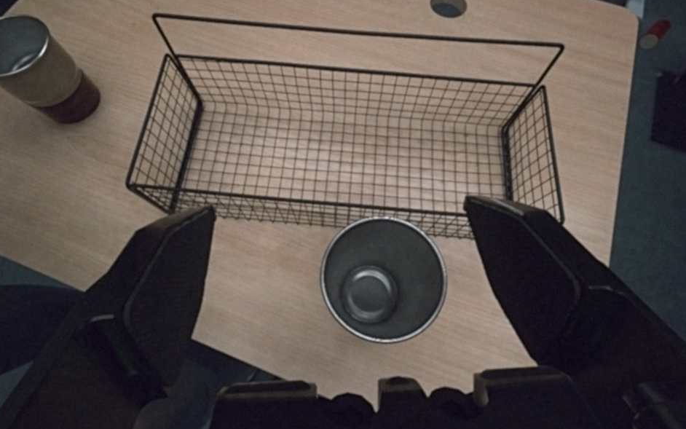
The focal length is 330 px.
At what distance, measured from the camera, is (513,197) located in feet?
1.15

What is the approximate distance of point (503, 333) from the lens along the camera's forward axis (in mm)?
313

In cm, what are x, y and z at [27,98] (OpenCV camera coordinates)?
(-32.2, -11.8, 33.7)

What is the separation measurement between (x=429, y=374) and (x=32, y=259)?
40.8cm

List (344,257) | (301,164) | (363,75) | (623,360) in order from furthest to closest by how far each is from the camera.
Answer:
(363,75) > (301,164) > (344,257) > (623,360)

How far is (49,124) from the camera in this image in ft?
1.26

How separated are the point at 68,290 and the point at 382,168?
479 mm

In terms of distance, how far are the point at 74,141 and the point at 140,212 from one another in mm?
126

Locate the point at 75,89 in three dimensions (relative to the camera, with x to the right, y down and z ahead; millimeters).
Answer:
(-292, -136, 360)

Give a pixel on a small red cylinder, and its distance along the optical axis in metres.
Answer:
[650,38], 1.205 metres

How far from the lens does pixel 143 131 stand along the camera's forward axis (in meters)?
0.29

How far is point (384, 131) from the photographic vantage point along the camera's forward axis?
1.271 feet

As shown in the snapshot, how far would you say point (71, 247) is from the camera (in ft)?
1.10

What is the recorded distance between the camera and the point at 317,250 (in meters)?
0.34

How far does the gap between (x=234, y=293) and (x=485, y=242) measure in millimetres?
279

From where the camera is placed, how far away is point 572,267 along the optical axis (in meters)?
0.07

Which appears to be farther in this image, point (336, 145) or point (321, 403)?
point (336, 145)

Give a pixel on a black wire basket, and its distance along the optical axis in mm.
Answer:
(274, 25), 285 mm

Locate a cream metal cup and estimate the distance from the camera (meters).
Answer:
(39, 57), 0.313 meters
